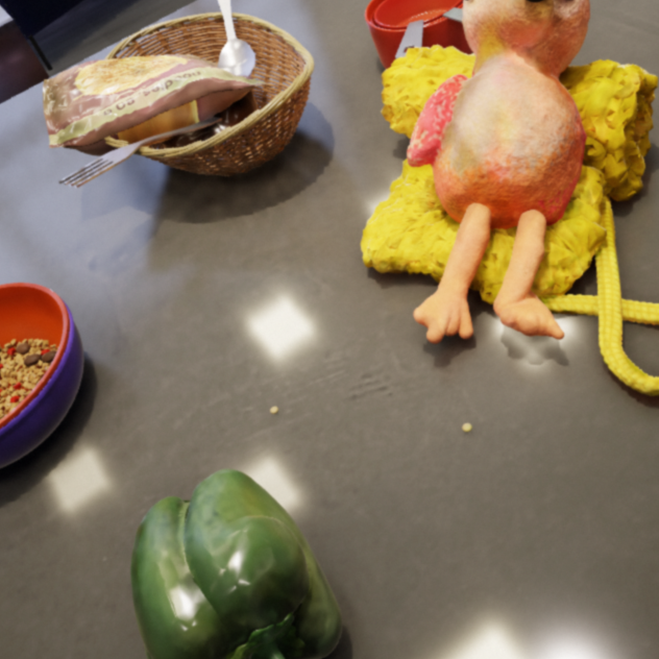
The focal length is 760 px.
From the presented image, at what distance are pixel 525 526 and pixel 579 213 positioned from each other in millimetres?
186

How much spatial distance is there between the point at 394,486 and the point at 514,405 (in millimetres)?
76

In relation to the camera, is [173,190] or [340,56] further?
[340,56]

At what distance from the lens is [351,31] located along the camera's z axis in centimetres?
71.8

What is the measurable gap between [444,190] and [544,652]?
247 millimetres

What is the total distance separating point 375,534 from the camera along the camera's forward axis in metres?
0.371

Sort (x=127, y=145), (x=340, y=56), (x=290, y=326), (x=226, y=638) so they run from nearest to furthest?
(x=226, y=638) → (x=290, y=326) → (x=127, y=145) → (x=340, y=56)

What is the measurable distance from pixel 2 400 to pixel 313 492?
22.9 cm

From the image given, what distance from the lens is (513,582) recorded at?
33.7cm

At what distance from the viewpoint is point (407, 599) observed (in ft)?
1.136

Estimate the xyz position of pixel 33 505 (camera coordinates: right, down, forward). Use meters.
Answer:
(-0.171, 0.101, 0.447)

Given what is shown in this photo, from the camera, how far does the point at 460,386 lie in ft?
1.357

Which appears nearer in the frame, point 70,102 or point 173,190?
point 70,102

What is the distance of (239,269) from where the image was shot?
1.748 ft

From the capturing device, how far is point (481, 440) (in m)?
0.388

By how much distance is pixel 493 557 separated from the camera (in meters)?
0.347

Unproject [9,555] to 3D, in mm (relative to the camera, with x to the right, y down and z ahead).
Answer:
(-176, 125, 428)

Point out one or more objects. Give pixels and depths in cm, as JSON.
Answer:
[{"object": "green bell pepper", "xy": [267, 618], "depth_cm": 29.6}, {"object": "red measuring cups", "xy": [381, 35], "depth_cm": 61.2}, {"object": "wicker basket", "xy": [227, 163], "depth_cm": 56.4}, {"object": "pink plush toy", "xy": [507, 157], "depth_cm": 40.6}, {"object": "purple bowl", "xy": [51, 411], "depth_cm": 45.1}, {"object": "snack packet", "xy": [124, 104], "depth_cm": 58.1}]
